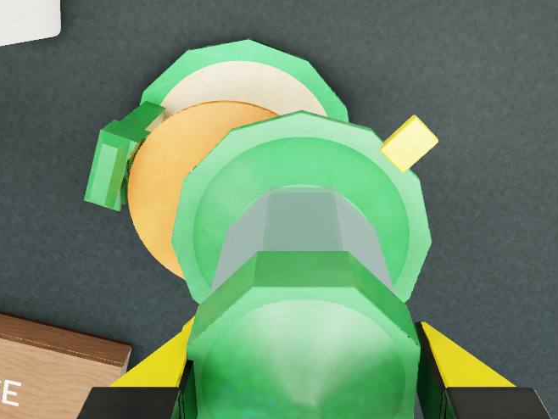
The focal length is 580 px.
Please report the distance between the lens and the green container at 281,269. Answer: Measured from the camera, the green container at 281,269 is 153 mm away.
Please report the distance between the lens and the spot at 169,72. Answer: Measured from the camera, the spot at 169,72 is 376 mm away.
Please report the distance between the lens and the spot at 497,226. Answer: Measured from the camera, the spot at 497,226 is 418 mm away.
Please report the distance between the lens and the spot at 239,23. Answer: Measured from the camera, the spot at 239,23 is 371 mm away.
